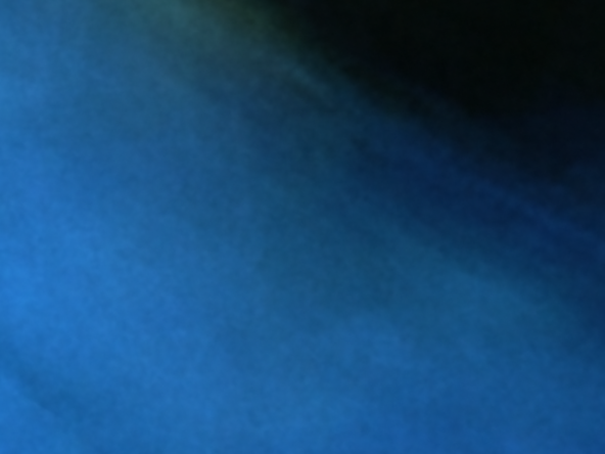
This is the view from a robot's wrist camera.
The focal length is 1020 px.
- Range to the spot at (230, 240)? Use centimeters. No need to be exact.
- roughly 22 centimeters
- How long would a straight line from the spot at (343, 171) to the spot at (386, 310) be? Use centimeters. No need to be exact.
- roughly 3 centimeters
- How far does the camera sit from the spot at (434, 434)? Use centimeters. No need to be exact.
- roughly 21 centimeters
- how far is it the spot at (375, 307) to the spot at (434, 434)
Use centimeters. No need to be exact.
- roughly 3 centimeters
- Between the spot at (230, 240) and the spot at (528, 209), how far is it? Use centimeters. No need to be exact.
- roughly 6 centimeters
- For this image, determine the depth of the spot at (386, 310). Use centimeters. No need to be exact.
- roughly 22 centimeters
